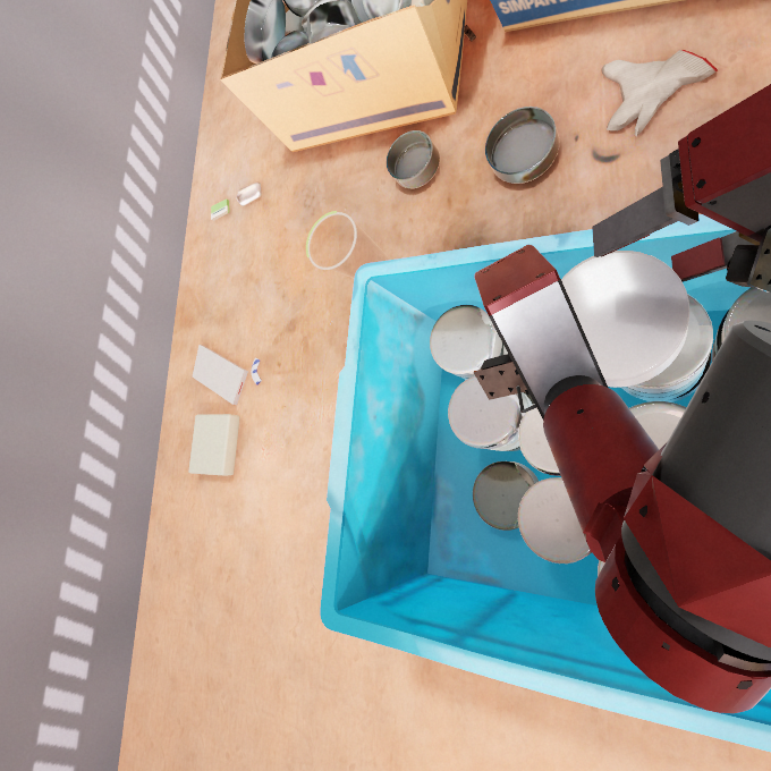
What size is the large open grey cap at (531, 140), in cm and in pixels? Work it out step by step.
True span ≈ 11.7 cm
Edges: (488, 162), (556, 128)
Span in the image = √((556 − 488)² + (162 − 128)²) = 76 px
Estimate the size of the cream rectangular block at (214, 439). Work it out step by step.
True span ≈ 12.0 cm
Edges: (211, 474), (217, 414)
Span in the image = √((217 − 211)² + (474 − 414)²) = 60 px
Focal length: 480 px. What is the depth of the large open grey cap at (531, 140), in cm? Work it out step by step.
Depth = focal length × true span / span in the image = 480 × 11.7 / 76 = 73.9 cm
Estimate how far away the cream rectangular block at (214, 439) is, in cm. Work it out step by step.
Depth = focal length × true span / span in the image = 480 × 12.0 / 60 = 96.0 cm
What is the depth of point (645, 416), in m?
0.503
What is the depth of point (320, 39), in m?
0.758
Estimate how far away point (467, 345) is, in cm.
63.4
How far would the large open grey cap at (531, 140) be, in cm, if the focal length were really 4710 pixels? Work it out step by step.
Depth = focal length × true span / span in the image = 4710 × 11.7 / 76 = 725.1 cm
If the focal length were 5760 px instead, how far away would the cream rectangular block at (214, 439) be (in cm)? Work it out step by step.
Depth = focal length × true span / span in the image = 5760 × 12.0 / 60 = 1152.0 cm
